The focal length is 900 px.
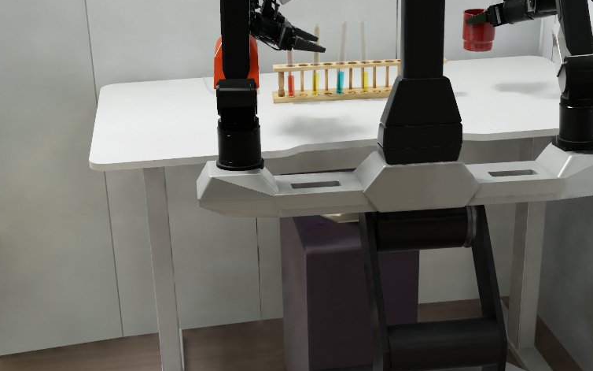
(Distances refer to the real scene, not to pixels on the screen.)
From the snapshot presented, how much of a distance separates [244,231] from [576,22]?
117.1 cm

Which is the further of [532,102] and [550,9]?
[532,102]

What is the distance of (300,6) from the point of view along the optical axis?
7.631ft

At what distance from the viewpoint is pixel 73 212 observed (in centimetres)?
242.1

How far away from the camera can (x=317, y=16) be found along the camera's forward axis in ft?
7.68

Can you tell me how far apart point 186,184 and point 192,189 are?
0.074ft

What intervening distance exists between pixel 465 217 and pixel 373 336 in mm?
285

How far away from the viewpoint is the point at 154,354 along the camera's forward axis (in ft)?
8.23

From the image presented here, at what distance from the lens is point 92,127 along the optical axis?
2348mm

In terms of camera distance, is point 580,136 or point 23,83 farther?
point 23,83

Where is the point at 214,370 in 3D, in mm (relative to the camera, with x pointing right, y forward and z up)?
(-222, 2430, -500)

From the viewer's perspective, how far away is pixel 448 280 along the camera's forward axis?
2.70 m

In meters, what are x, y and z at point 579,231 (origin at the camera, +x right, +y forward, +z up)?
(0.731, 2.323, -0.120)

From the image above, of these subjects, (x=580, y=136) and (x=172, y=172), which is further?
(x=172, y=172)

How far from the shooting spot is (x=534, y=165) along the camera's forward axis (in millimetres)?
1751

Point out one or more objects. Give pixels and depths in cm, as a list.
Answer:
- wooden test tube rack (378, 91): 214.4 cm

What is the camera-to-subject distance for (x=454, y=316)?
265.7 centimetres

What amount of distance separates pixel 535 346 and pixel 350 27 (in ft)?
3.33
